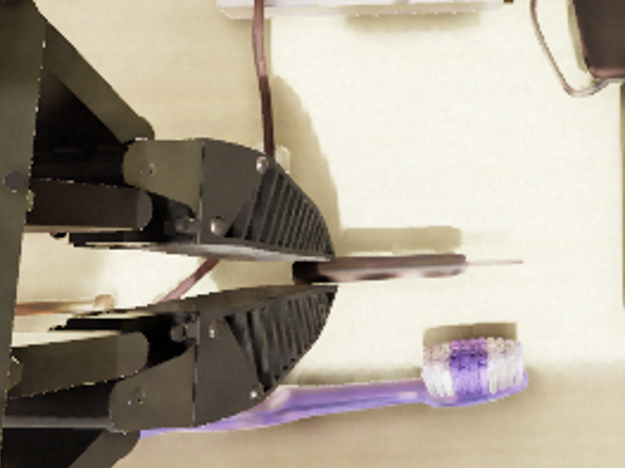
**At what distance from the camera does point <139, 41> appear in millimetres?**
~241 mm.

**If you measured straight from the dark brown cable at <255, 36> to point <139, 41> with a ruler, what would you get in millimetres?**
~49 mm.

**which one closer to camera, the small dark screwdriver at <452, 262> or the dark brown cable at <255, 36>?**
The small dark screwdriver.

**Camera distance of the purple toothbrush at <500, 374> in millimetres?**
~177 mm.

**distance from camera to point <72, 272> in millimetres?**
~241 mm.

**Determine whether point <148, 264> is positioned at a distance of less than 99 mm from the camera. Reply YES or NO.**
NO.

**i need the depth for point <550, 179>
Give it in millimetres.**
~191 mm.

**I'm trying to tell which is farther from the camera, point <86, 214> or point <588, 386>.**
Point <588, 386>.

